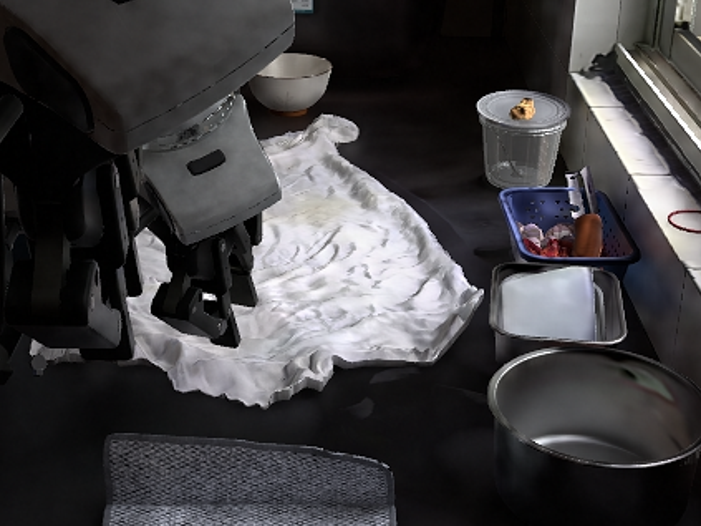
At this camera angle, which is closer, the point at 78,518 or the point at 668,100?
the point at 78,518

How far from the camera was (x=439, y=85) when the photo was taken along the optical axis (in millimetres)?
1605

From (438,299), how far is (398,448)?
0.223 metres

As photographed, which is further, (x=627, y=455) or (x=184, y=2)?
(x=627, y=455)

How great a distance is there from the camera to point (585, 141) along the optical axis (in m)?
1.230

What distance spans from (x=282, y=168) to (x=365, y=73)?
0.327 metres

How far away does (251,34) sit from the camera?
310mm

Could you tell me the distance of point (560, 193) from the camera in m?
1.120

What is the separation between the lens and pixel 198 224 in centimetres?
64.8

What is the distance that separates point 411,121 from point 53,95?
117.3 cm

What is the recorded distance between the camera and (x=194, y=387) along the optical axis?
0.889 m

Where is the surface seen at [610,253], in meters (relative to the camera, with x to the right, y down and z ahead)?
(0.232, -0.009, 1.053)

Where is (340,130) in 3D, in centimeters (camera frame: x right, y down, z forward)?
(-1.2, -15.6, 138.9)

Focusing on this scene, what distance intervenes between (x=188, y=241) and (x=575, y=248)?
0.460 m

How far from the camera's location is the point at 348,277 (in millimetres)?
1061

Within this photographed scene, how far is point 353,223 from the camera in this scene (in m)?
1.170

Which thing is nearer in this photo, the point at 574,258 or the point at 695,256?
the point at 695,256
